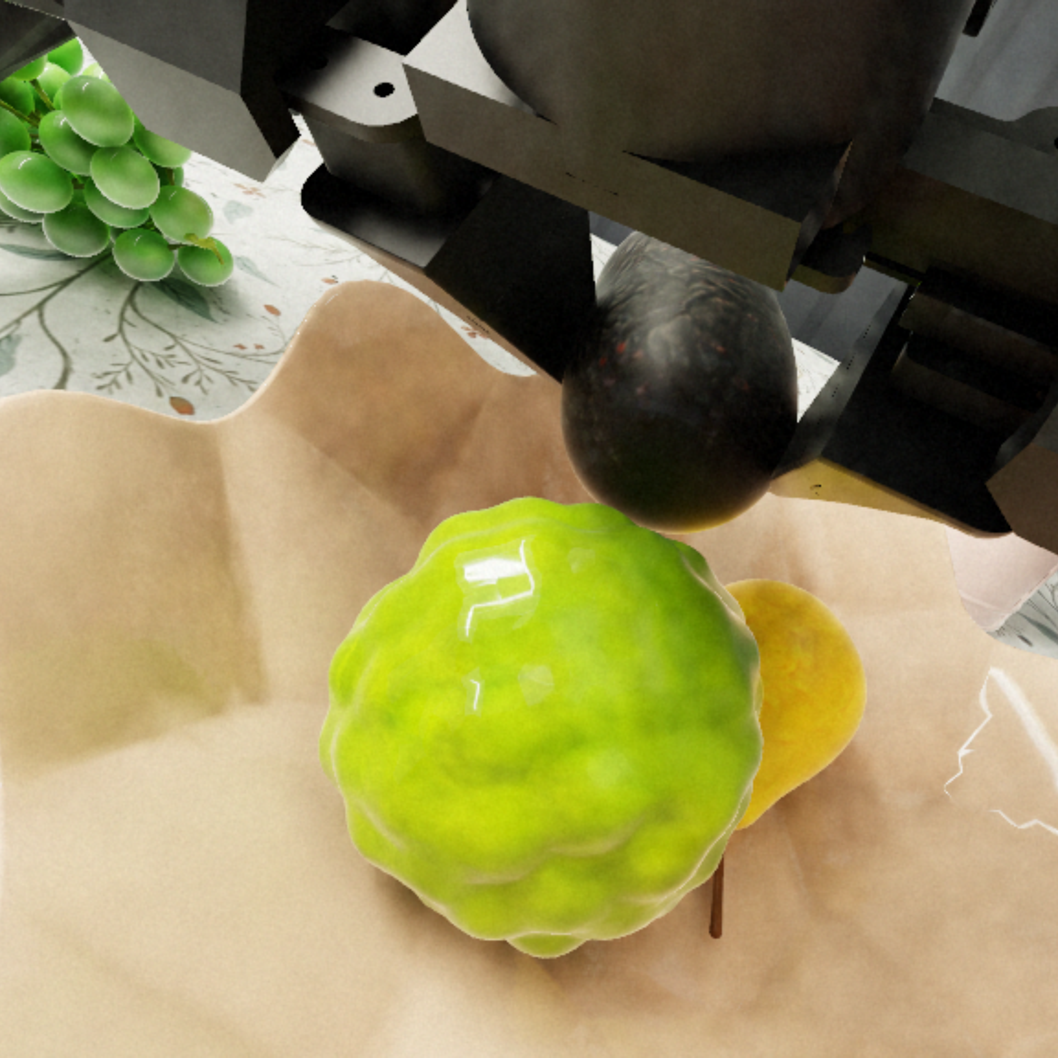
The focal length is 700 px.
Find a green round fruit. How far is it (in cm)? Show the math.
Location: (495, 691)
Opposite edges: (445, 916), (646, 527)
Apparent span = sqrt((646 - 445)^2 + (916 - 527)^2) = 438 px
Actual span: about 6.5 cm
Depth = focal length * actual span / apparent span = 700 * 6.5 / 438 = 10.4 cm
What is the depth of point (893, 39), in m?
0.06
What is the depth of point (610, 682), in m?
0.10
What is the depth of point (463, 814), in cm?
9.5
